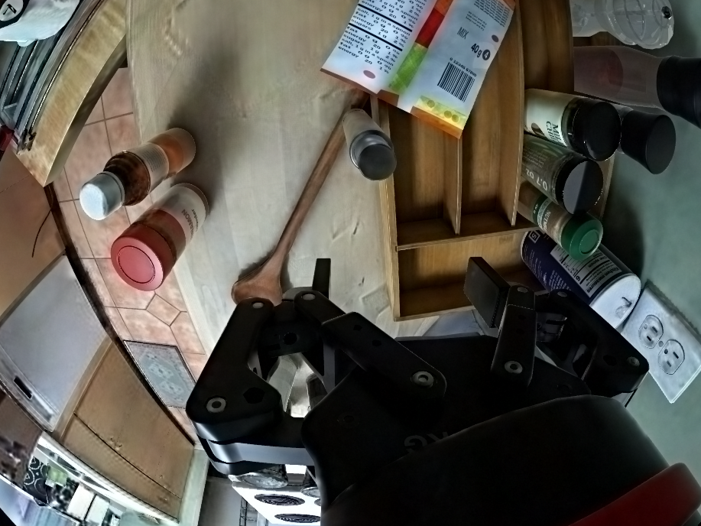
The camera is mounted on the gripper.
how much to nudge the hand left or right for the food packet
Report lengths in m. right by 0.017
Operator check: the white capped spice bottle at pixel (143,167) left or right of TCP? left
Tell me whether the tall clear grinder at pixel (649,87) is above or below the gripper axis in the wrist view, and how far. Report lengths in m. up by 0.136
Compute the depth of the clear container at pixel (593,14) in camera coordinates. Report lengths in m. 0.164
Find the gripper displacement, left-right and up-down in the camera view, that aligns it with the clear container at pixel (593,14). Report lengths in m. right by 0.197 and up by 0.206
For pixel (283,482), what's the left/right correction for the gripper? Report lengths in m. left by 0.097
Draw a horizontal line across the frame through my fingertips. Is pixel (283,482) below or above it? below
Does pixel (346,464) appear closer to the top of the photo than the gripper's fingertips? no
